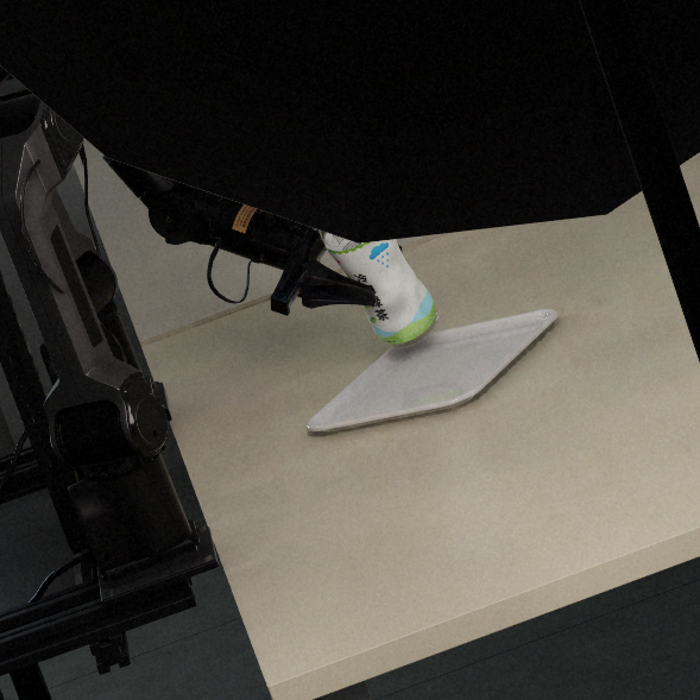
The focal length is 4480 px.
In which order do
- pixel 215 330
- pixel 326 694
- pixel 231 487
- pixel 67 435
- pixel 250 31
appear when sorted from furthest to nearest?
pixel 215 330 > pixel 231 487 > pixel 67 435 > pixel 326 694 > pixel 250 31

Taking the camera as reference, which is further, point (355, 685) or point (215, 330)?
point (215, 330)

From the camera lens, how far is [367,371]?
15.060ft

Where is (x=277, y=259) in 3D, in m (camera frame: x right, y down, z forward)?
(-0.074, -0.092, 4.564)

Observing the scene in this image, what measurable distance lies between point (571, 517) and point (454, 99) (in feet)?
4.355

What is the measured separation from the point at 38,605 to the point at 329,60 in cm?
164.1

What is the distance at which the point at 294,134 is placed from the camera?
2.660 m

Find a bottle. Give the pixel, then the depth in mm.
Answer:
(384, 269), 4515 mm

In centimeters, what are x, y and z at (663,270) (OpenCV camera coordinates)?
(32.4, -8.2, 462.8)

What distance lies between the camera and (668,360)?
4.290 meters

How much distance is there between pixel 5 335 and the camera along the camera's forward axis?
14.323ft

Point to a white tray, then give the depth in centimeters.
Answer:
(379, 395), 451.8 centimeters

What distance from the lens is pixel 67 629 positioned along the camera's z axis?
13.446 feet

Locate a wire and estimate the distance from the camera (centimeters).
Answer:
(17, 453), 469.1 centimeters

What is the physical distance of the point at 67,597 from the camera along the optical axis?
13.670 ft

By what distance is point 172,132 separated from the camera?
2.692 meters

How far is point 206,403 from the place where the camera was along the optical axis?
4745 millimetres

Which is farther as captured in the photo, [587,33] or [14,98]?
[14,98]

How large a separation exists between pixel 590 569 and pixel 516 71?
119.7 cm

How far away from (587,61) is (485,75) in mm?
61
